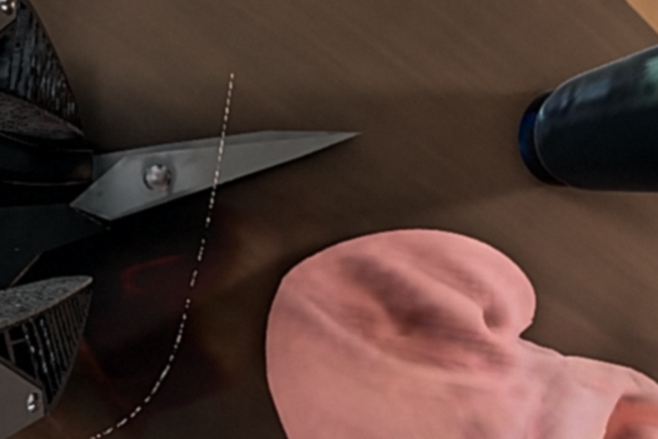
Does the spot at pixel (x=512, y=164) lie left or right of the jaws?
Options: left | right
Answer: right
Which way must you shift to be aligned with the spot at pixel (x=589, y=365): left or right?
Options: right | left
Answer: right
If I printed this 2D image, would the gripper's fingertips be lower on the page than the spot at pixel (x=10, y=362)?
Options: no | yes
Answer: no
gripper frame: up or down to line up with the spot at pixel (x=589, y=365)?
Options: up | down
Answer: down
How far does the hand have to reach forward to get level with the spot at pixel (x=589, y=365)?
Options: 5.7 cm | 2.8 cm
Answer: 5.7 cm
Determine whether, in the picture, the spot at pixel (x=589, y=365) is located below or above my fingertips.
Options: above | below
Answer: below
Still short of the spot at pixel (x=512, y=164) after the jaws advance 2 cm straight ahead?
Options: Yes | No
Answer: Yes
